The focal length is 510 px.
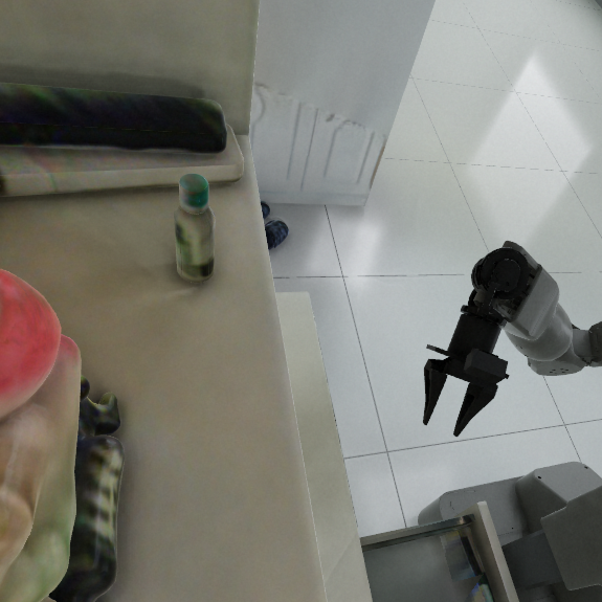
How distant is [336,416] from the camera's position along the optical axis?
1.837m

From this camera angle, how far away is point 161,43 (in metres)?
0.318

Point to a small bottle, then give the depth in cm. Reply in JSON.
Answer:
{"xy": [192, 258], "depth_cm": 27.5}

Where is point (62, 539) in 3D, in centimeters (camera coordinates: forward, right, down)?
(16.8, -7.2, 7.5)

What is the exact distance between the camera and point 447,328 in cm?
214.9

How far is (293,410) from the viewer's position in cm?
25.6

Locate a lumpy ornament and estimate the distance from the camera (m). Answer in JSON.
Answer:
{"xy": [38, 496], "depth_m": 0.160}

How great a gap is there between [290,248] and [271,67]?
71.4 cm

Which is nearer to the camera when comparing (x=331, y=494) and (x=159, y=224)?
(x=159, y=224)

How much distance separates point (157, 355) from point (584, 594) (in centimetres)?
147.7

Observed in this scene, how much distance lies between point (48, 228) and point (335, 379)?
1.684 metres

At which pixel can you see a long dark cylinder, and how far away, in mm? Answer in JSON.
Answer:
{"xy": [108, 130], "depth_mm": 305}

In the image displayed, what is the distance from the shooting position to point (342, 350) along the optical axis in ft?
6.587

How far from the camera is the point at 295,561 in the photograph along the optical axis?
21.5 centimetres

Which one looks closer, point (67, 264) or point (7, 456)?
point (7, 456)

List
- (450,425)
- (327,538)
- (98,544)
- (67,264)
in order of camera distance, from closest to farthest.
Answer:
(98,544) < (67,264) < (327,538) < (450,425)

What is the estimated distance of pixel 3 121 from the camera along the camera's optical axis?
0.964 feet

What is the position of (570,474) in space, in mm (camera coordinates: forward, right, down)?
(1412, 825, 533)

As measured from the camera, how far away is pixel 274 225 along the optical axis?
2.250m

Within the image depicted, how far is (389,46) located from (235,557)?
1.975 m

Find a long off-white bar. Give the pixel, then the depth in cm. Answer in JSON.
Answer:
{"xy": [110, 165], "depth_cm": 31.1}
